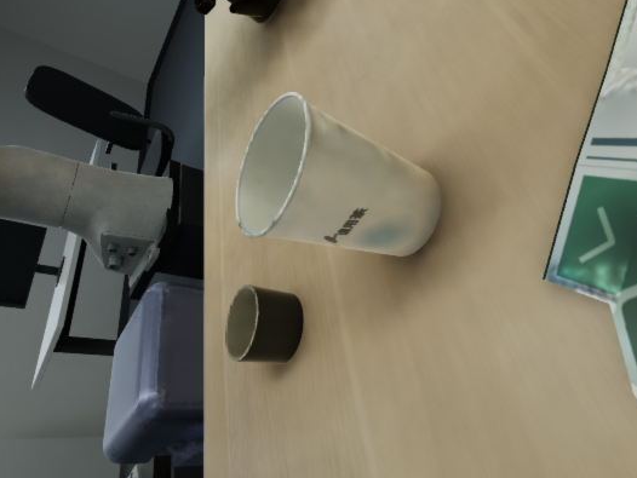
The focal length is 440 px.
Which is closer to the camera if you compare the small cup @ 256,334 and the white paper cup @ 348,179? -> white paper cup
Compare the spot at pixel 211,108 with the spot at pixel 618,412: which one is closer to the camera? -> spot at pixel 618,412
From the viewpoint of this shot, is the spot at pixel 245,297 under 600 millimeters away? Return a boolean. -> True
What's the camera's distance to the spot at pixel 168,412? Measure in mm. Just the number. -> 572
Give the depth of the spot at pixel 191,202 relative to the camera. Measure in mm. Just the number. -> 762
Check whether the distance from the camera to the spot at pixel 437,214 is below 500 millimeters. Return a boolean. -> True
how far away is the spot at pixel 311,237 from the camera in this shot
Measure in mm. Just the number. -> 217
